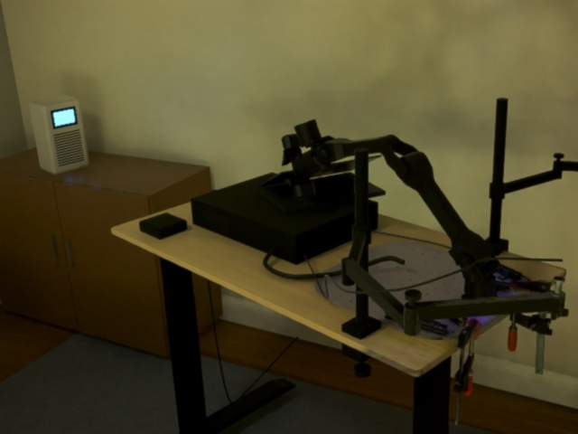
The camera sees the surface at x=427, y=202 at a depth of 5.7 feet.
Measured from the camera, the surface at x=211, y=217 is 7.3 feet away.
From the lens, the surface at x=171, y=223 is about 7.3 feet away.
